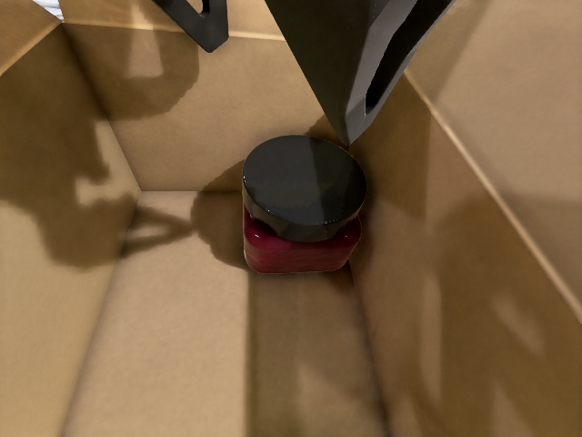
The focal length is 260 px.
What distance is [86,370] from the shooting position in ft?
0.506

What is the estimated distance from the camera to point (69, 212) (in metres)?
0.142

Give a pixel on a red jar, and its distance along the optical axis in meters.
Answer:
[323, 253], 0.181 meters

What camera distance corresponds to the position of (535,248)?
0.252 ft

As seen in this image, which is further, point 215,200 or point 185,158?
point 215,200

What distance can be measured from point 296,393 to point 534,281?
0.139 m

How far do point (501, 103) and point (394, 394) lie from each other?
0.505ft

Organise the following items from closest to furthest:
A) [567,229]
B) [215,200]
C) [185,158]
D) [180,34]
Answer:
1. [567,229]
2. [180,34]
3. [185,158]
4. [215,200]

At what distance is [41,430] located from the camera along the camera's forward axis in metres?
0.123

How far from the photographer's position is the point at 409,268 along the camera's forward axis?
0.136 meters

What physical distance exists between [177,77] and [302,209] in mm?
114

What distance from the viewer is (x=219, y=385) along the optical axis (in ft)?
0.516

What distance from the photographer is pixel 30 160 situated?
4.58 inches

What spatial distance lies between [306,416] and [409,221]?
0.128m

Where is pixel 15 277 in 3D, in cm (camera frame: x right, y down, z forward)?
(-11.5, 2.5, 10.9)

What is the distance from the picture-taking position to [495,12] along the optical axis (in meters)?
0.120

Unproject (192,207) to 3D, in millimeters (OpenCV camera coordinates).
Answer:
(-88, -10, 233)

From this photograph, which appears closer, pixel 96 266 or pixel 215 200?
pixel 96 266
